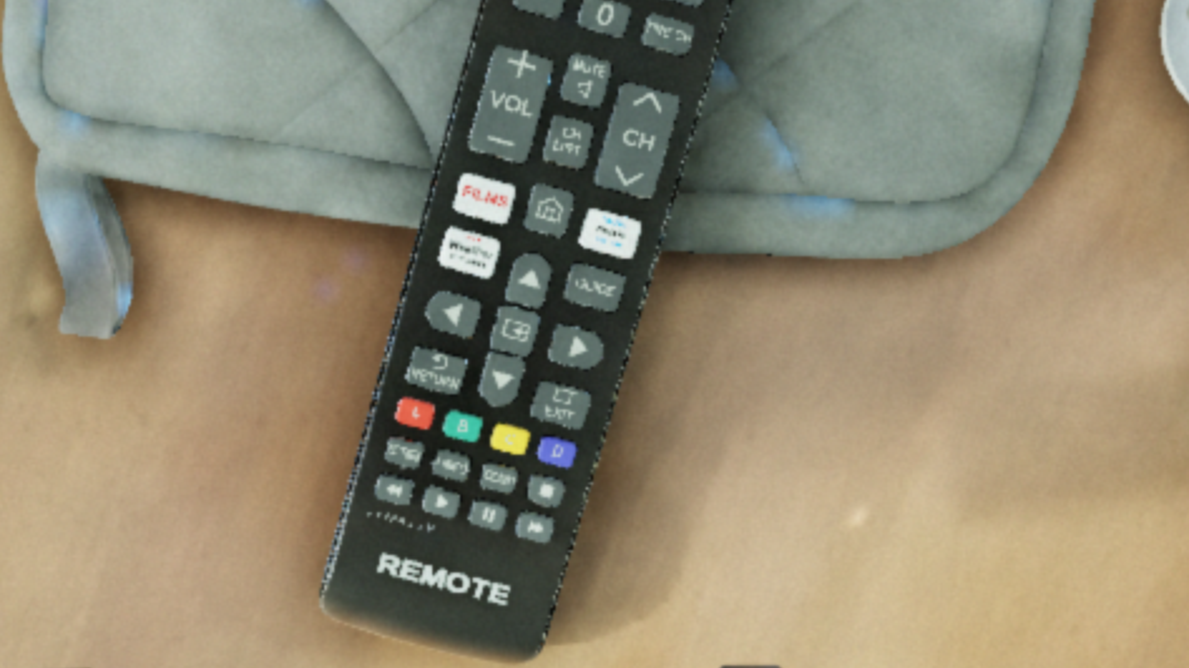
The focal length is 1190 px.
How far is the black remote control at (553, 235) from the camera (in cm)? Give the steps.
Real size ~ 4.4 cm
Edge pixels: (425, 198), (655, 265)
Size in pixels = sqrt((655 - 425)**2 + (265 - 198)**2) = 240 px
Distance = focal length * real size / size in pixels = 1190 * 4.4 / 240 = 21.8 cm
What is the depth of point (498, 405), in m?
0.218
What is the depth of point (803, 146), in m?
0.237
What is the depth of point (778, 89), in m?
0.236
